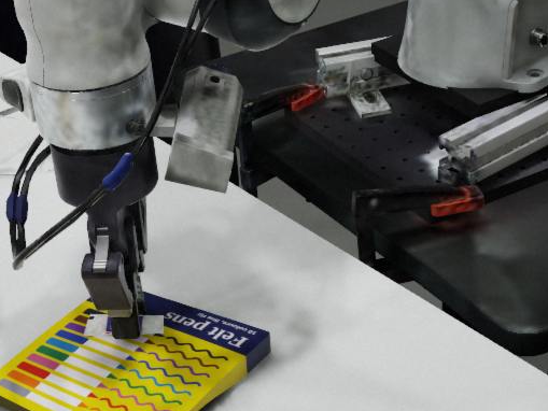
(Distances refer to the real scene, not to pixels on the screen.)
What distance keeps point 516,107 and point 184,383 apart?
43.8 centimetres

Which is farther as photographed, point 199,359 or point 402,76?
point 402,76

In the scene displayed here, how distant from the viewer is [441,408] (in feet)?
3.430

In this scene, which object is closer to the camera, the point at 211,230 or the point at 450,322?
the point at 450,322

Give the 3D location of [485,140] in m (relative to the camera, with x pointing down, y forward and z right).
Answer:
(-0.057, 1.251, 0.186)

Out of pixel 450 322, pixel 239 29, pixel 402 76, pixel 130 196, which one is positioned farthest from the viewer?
pixel 402 76

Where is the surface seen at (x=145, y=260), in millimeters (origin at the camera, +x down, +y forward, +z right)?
(48, 1242, -112)

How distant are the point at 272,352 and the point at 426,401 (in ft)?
0.442

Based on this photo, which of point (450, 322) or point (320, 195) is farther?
point (320, 195)

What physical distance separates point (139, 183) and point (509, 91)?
42.4cm

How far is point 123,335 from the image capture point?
43.55 inches

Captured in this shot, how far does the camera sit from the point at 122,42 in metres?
0.970

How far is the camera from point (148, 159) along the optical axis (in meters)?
1.029

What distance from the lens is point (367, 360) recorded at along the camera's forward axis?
3.609 feet

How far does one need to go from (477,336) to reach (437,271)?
0.306 ft

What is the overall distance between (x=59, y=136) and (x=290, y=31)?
0.578 feet

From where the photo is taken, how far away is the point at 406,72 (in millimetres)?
1349

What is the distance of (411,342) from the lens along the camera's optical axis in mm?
1116

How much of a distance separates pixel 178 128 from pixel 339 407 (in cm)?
24.0

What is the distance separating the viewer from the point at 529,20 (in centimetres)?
129.9

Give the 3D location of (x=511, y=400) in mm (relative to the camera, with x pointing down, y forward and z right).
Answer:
(144, 1047, 176)

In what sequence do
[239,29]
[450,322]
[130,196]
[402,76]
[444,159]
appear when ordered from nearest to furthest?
[239,29] < [130,196] < [450,322] < [444,159] < [402,76]

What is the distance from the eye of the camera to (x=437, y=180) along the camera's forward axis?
4.263 feet
